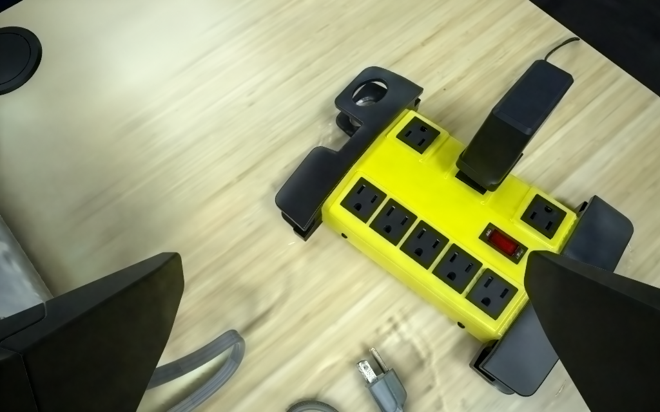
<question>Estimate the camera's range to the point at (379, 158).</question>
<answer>Close to 13.7 in.</answer>
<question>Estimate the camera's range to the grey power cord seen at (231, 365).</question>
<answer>Close to 12.7 in.</answer>
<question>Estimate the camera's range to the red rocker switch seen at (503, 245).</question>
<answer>Close to 12.5 in.</answer>
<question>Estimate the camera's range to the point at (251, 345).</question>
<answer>Close to 13.6 in.</answer>
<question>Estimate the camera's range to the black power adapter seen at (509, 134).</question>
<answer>Close to 11.1 in.</answer>
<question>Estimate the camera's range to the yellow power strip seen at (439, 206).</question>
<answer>Close to 13.1 in.</answer>
